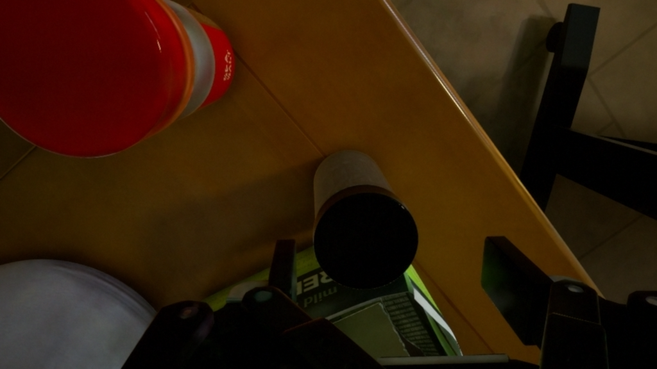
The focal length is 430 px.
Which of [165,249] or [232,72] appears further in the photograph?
[165,249]

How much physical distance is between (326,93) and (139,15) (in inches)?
5.81

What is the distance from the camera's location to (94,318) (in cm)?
23.6

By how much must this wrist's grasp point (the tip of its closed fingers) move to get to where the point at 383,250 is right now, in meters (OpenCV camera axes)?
(0.000, 0.000, 0.012)

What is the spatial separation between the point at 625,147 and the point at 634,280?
78.8 cm

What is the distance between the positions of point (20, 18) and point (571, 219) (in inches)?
55.32

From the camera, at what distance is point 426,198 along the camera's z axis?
10.81 inches

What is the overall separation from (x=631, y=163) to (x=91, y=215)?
835mm

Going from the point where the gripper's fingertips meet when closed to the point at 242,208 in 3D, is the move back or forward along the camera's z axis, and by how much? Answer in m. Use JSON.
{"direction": "forward", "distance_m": 0.100}

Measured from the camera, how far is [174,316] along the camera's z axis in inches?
4.19

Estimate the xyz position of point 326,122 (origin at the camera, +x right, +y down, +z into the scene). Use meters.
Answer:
(-0.001, -0.037, 0.258)

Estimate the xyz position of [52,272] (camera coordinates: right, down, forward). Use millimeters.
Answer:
(-164, 52, 255)

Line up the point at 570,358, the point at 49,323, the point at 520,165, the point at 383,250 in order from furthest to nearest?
the point at 520,165, the point at 49,323, the point at 383,250, the point at 570,358

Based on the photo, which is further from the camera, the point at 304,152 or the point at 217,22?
the point at 304,152

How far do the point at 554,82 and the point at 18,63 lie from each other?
1.101m

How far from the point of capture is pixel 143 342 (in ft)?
0.318

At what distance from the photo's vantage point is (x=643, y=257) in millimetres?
1310

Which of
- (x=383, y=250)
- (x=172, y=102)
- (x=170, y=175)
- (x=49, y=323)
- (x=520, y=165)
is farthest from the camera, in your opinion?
(x=520, y=165)

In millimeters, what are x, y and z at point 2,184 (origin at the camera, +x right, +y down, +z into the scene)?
(-197, 0, 260)

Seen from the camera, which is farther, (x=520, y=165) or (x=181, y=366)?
(x=520, y=165)

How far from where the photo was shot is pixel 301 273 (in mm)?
251

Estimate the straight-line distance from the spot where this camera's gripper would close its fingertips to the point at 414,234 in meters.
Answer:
0.018

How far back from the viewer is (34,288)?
23.5 cm

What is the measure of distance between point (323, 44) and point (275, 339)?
18.6 centimetres

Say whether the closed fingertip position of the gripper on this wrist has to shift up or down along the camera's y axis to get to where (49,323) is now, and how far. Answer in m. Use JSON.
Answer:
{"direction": "down", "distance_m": 0.042}

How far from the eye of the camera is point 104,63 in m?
0.117

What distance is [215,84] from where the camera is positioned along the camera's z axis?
7.64 inches
